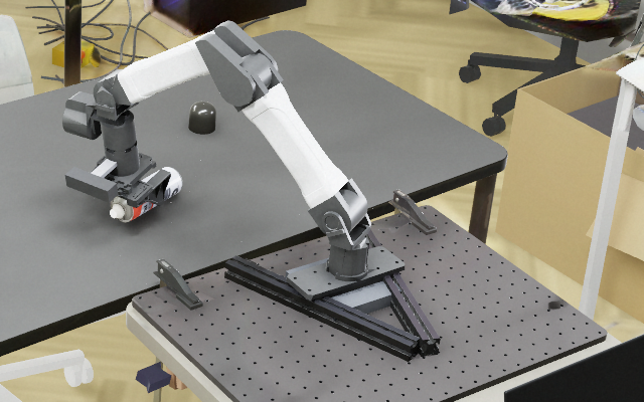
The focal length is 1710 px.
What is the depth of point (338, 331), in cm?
272.4
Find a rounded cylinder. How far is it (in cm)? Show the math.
Location: (206, 111)
Edge pixels: (201, 134), (203, 101)
Span in pixels = sqrt((203 - 201)^2 + (134 - 101)^2) = 33 px
Physical span ≈ 6.4 cm
Distance = focal length * physical span / span in pixels = 1710 * 6.4 / 33 = 331.6 cm
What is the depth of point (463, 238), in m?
3.005
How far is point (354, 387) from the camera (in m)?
2.598
